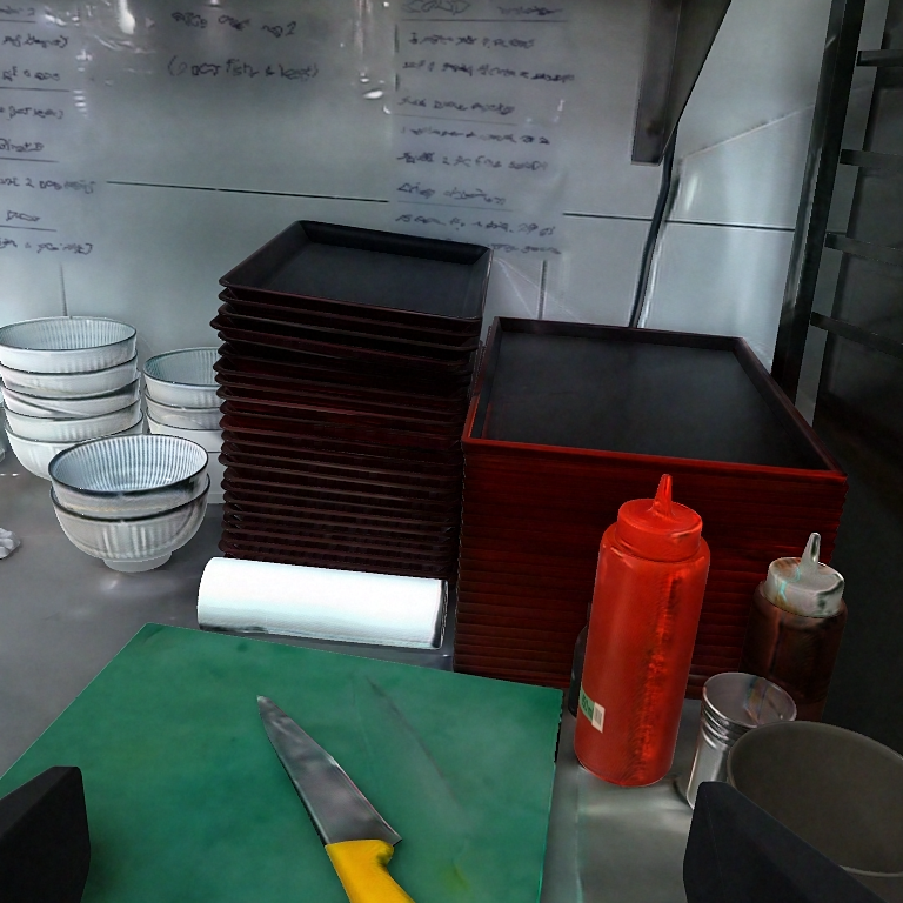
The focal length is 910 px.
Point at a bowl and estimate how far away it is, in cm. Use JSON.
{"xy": [91, 483], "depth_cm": 98.0}
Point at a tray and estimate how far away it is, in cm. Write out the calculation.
Position in the image: (756, 434)
Edge pixels: (476, 383), (800, 412)
Span in the image = sqrt((800 - 476)^2 + (412 - 383)^2) = 325 px
Physical span: about 30.3 cm
Distance = focal length * physical span / span in the image = 910 * 30.3 / 325 = 84.8 cm
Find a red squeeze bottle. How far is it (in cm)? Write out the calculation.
Position in the image: (629, 587)
Edge pixels: (585, 648), (690, 666)
Span in the image = sqrt((690 - 585)^2 + (666 - 648)^2) = 107 px
Physical span: about 7.6 cm
Distance = focal length * physical span / span in the image = 910 * 7.6 / 107 = 64.6 cm
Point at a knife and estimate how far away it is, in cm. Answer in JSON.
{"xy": [341, 825], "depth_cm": 60.8}
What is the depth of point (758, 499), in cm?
71.5
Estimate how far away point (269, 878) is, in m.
0.575
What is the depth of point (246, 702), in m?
0.736
